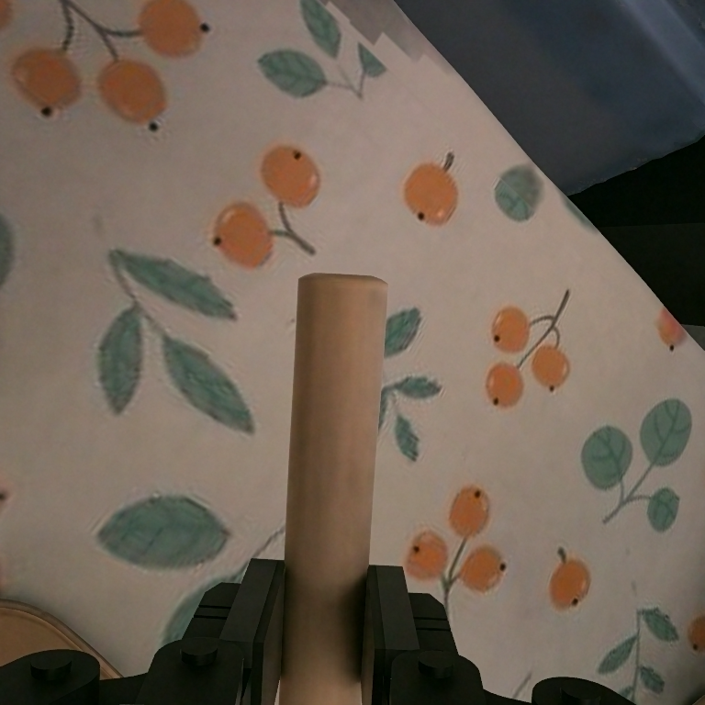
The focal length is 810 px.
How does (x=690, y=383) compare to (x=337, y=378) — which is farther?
(x=690, y=383)

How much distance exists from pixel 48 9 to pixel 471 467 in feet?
0.80

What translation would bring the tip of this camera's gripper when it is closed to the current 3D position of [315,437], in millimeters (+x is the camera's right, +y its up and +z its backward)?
(-1, 36, 8)

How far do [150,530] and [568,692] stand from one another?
0.22 metres

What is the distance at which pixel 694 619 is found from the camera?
437 mm

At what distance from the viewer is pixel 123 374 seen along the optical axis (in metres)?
0.29

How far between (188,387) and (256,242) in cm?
6.0

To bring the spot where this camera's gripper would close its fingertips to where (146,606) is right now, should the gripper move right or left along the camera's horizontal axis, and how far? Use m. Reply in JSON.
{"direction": "left", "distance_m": 0.071}

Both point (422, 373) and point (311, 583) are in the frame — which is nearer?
point (311, 583)

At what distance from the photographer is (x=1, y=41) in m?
0.26

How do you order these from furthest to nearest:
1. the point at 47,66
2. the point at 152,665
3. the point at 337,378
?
1. the point at 47,66
2. the point at 337,378
3. the point at 152,665

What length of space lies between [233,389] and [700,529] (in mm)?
275

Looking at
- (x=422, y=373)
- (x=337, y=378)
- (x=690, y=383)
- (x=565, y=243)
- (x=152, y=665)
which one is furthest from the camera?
(x=690, y=383)

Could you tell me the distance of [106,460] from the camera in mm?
288

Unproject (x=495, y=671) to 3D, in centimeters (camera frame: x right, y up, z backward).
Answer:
(6.7, -14.9, -37.9)

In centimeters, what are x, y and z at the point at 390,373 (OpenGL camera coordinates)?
(1.6, -0.9, -33.7)

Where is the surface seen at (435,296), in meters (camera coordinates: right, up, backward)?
(0.035, 0.023, -0.342)

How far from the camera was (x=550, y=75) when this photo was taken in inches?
19.05

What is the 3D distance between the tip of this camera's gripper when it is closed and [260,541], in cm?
17.5

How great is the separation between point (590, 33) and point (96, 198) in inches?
12.13

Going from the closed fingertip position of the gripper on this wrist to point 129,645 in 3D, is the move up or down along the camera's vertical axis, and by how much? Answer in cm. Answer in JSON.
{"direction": "down", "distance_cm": 5.8}

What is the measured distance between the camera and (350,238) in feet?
1.06

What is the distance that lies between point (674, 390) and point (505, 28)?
226 mm

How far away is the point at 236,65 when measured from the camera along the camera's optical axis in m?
0.29

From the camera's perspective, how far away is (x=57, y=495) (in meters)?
0.28

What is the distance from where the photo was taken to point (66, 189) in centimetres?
27.3

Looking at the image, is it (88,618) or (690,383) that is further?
(690,383)
